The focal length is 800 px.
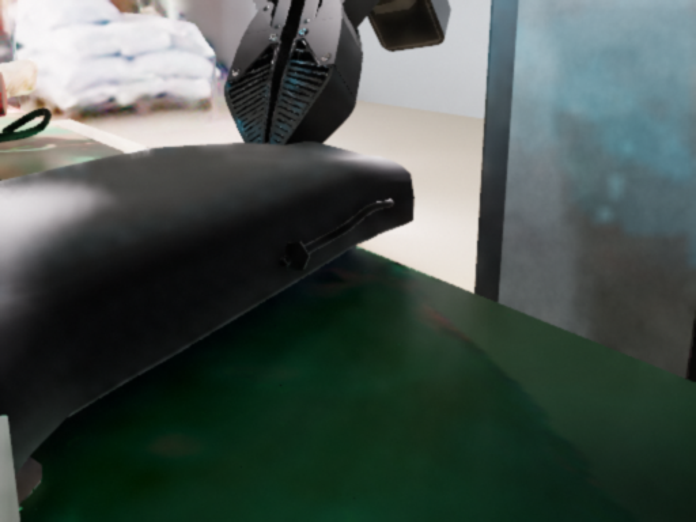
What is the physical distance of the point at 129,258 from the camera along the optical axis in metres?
0.20

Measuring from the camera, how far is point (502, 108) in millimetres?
395

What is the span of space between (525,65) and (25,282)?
27.2 centimetres

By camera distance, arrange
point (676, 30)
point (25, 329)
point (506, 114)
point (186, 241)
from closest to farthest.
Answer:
point (25, 329), point (186, 241), point (676, 30), point (506, 114)

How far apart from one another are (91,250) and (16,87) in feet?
2.70

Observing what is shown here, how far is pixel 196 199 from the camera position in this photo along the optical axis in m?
0.25

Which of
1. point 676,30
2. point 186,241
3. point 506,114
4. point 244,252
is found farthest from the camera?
point 506,114

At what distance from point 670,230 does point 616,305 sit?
1.75 inches

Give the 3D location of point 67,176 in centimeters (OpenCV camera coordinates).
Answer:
(-9.9, -3.0, 28.3)

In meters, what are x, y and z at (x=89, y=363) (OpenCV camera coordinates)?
(-0.059, 0.023, 0.183)

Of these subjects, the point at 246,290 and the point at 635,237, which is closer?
the point at 246,290

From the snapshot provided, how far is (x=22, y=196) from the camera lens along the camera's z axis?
250mm

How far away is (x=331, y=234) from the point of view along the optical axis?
0.952ft

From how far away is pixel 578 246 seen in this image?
1.222 feet

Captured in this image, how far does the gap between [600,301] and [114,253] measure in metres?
0.24

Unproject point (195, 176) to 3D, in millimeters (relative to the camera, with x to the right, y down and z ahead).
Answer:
(-54, -30, 286)

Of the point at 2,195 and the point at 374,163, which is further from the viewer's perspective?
the point at 374,163

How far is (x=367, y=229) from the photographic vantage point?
1.083 feet

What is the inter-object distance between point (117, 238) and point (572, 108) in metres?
0.23

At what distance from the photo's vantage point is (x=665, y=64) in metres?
0.33

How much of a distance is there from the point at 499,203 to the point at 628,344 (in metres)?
0.10

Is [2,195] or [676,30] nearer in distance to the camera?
[2,195]

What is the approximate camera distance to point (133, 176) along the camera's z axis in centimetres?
28.4
